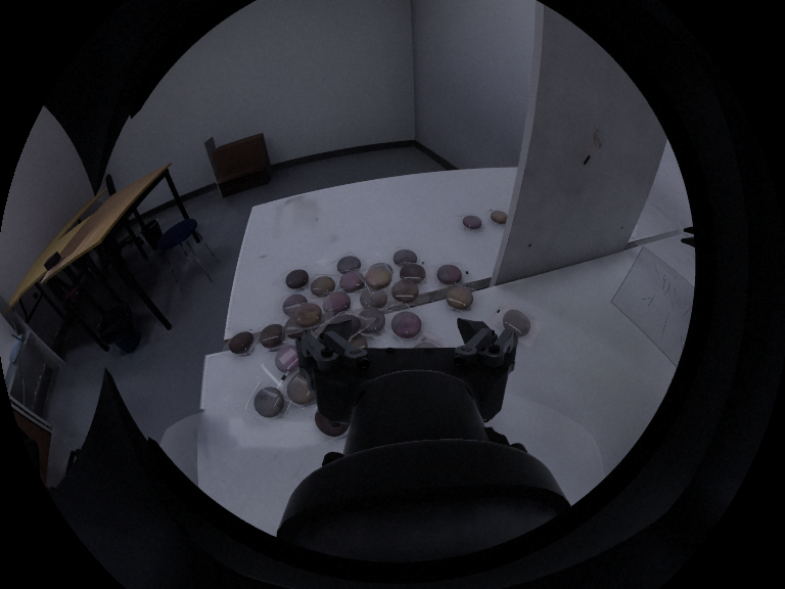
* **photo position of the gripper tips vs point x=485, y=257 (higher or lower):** lower
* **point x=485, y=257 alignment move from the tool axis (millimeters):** right 172, up 38
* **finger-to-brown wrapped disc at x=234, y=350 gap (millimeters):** 303
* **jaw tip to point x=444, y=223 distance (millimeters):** 434
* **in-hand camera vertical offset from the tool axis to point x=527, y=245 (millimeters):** up 66
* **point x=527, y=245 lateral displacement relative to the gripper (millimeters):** right 219
